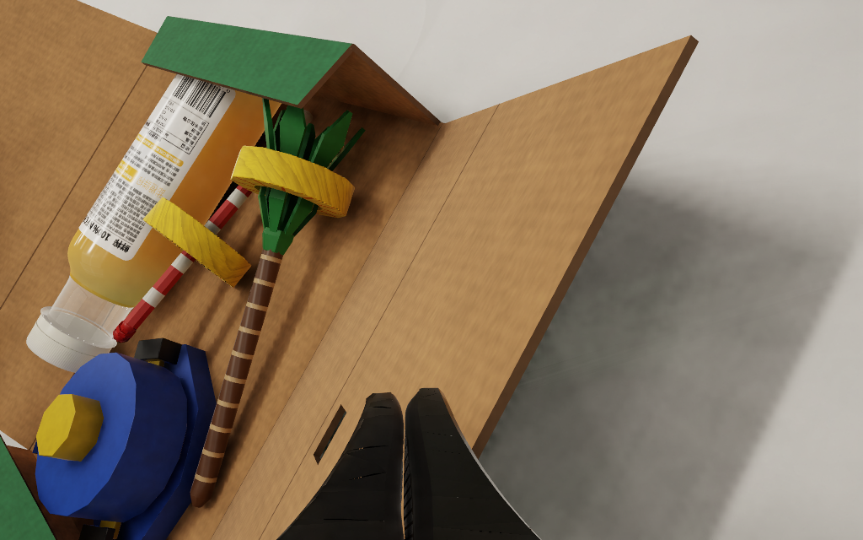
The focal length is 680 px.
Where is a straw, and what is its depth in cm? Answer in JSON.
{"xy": [136, 315], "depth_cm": 31.1}
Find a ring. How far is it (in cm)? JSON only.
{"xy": [283, 166], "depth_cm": 28.1}
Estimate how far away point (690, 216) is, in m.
0.225
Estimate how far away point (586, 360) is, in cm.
22.7
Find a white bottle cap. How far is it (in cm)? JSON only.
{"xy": [55, 344], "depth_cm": 34.9}
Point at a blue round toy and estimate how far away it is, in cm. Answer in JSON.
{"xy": [136, 429], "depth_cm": 28.2}
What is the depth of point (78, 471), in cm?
28.9
